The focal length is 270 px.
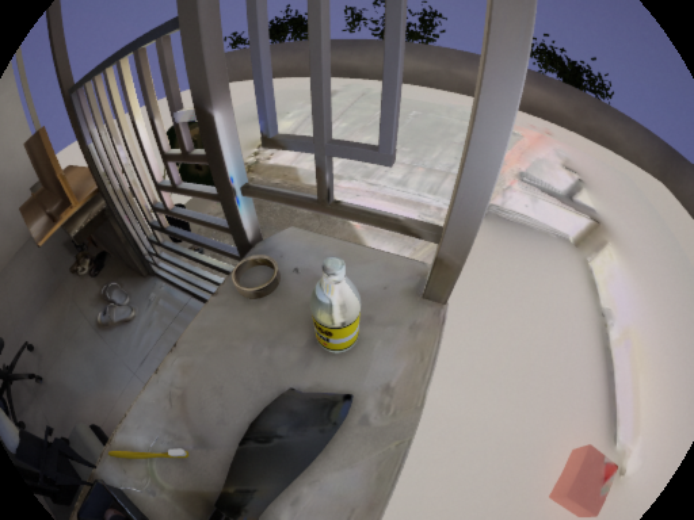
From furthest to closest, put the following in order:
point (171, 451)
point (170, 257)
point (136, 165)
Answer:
point (170, 257), point (136, 165), point (171, 451)

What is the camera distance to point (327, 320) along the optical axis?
13.40 inches

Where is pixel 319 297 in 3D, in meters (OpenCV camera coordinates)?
(-0.035, 0.047, 0.334)

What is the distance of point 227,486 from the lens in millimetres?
243

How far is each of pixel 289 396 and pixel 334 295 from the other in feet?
0.55

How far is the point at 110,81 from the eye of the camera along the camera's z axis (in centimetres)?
41.8

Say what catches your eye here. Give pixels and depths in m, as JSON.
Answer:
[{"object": "white slides", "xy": [106, 318], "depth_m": 0.959}, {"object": "tape roll", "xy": [263, 260], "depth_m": 0.536}, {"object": "yellow stick", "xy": [143, 455], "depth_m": 0.254}, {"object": "dark grey glove", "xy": [301, 423], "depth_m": 0.317}, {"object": "bottle", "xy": [342, 297], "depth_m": 0.327}, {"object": "wooden furniture", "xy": [71, 195], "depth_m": 0.692}]

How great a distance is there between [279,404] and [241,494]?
0.484 feet

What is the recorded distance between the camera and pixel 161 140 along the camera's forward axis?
0.51 m

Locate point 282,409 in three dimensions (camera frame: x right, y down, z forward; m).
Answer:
(-0.090, 0.210, 0.330)

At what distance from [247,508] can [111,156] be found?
3.554ft

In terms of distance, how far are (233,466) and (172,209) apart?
739mm

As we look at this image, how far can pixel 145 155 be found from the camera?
565 millimetres

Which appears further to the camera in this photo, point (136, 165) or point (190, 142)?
point (136, 165)

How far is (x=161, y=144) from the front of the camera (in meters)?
0.52

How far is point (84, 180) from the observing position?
0.91m

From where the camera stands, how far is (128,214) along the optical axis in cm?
88.3

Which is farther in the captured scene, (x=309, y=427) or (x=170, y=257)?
(x=170, y=257)
